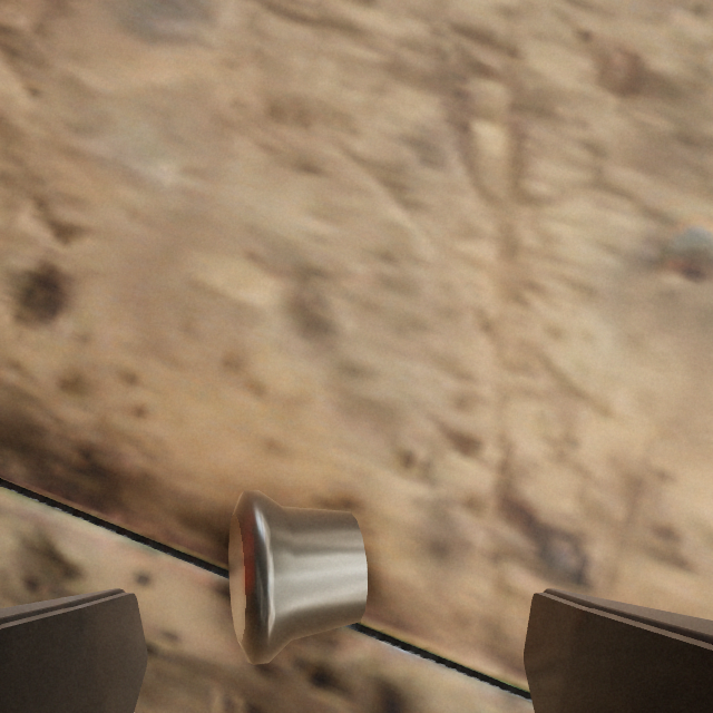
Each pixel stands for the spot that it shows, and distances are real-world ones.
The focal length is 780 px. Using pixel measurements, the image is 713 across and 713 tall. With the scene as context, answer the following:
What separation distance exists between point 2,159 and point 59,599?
82 millimetres

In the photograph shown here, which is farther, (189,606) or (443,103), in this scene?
(443,103)

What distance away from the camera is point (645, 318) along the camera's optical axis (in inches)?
4.73

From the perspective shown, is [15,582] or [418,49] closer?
[15,582]

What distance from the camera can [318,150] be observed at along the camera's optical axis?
0.127 meters

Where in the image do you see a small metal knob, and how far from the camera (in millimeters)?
(311, 577), 94 millimeters

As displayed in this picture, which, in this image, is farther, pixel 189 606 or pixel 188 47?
pixel 188 47

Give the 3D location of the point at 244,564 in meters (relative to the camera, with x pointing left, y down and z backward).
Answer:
(0.013, 0.025, -0.092)

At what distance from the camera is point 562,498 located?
11.3 cm

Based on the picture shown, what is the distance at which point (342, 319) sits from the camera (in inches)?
4.73

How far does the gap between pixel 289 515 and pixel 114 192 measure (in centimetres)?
6.2

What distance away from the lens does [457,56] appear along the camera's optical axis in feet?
0.431

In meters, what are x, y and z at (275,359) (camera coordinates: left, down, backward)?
(0.012, 0.000, -0.119)

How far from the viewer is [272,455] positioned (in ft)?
0.378

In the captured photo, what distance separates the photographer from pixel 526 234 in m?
0.123

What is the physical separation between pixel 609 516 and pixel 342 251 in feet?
0.185

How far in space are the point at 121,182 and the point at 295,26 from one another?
1.57 inches

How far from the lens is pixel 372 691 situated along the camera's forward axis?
105 mm
